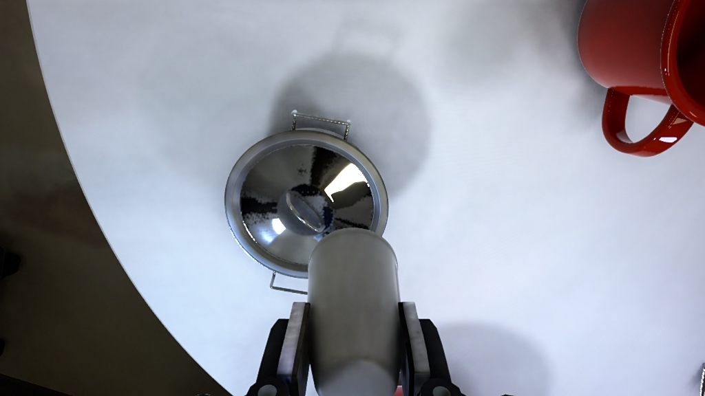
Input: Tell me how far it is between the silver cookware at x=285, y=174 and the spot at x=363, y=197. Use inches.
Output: Around 1.9 inches.
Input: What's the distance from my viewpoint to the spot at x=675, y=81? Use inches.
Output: I'd estimate 6.4 inches.
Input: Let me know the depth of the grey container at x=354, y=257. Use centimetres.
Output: Approximately 16.0 centimetres.
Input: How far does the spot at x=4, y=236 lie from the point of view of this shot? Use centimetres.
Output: 113.2 centimetres.
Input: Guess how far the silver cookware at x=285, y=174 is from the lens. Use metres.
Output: Around 0.226 metres.
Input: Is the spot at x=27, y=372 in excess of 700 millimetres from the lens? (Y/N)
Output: Y
